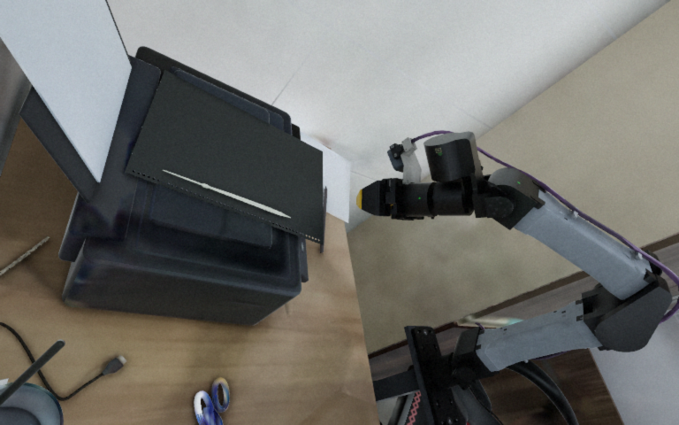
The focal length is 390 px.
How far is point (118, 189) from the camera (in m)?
0.46
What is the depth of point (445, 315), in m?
1.05
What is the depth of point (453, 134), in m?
0.59
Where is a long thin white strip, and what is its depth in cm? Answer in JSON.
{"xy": [251, 203], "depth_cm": 57.0}
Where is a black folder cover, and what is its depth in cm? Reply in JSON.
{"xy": [240, 163], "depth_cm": 59.9}
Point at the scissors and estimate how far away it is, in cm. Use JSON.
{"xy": [210, 419], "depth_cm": 52.4}
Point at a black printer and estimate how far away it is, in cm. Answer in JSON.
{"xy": [224, 267], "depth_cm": 50.2}
